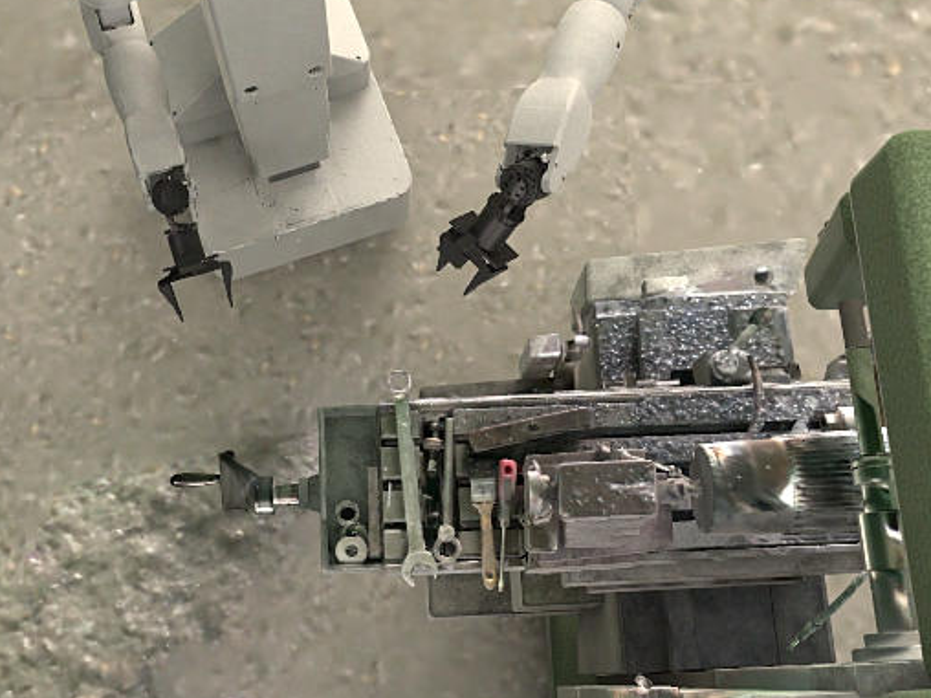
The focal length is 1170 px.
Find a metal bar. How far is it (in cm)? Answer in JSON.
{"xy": [554, 424], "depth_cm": 170.8}
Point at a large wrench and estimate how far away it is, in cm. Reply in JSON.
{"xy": [405, 431], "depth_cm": 170.5}
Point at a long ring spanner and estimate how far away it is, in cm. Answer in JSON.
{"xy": [444, 535], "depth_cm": 166.6}
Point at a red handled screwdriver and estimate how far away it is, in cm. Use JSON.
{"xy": [503, 506], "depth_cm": 167.1}
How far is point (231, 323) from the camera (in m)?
2.802
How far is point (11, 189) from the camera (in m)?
2.879
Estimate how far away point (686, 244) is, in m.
2.899
